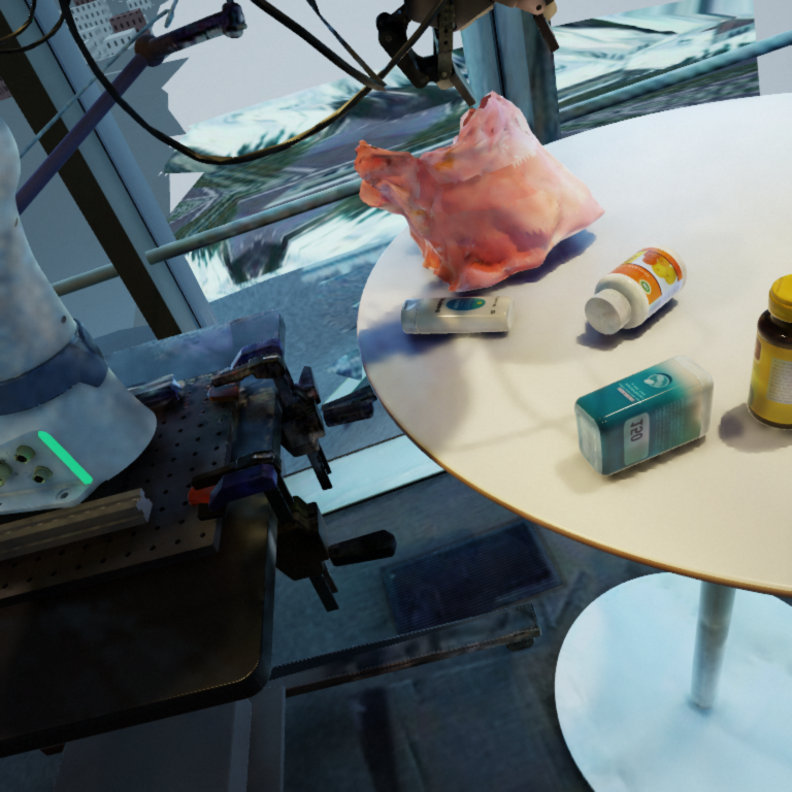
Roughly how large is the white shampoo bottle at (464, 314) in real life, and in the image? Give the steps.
True size ≈ 10.2 cm
Opposite edges: (415, 316), (514, 313)
Size in pixels = sqrt((514 - 415)^2 + (316 - 313)^2) = 99 px
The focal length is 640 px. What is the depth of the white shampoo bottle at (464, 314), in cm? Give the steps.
Depth = focal length * true size / size in pixels = 640 * 10.2 / 99 = 65.9 cm
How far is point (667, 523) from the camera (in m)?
0.437
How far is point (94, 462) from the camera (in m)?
0.666
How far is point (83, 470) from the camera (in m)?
0.660
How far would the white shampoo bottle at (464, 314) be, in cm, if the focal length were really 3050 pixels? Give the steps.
Depth = focal length * true size / size in pixels = 3050 * 10.2 / 99 = 314.2 cm
